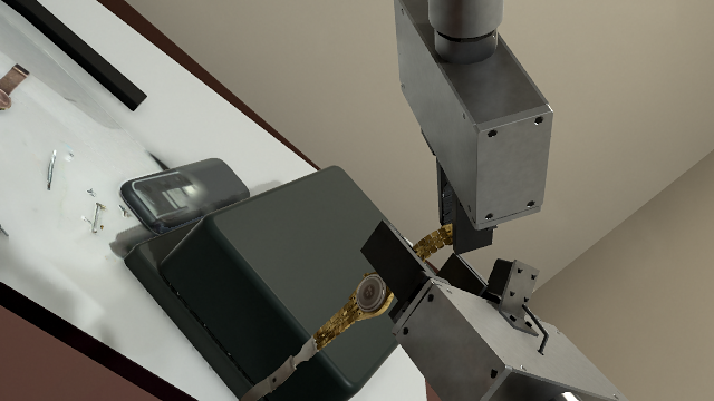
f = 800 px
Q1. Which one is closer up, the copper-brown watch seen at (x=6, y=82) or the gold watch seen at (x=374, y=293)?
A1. the gold watch

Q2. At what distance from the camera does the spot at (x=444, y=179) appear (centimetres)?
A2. 56.7 cm

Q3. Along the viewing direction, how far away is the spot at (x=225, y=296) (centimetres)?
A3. 92.0 cm

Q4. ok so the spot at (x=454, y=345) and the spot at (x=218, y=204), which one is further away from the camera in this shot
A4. the spot at (x=218, y=204)

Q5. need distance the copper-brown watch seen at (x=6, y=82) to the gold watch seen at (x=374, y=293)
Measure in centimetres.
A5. 67.2 cm

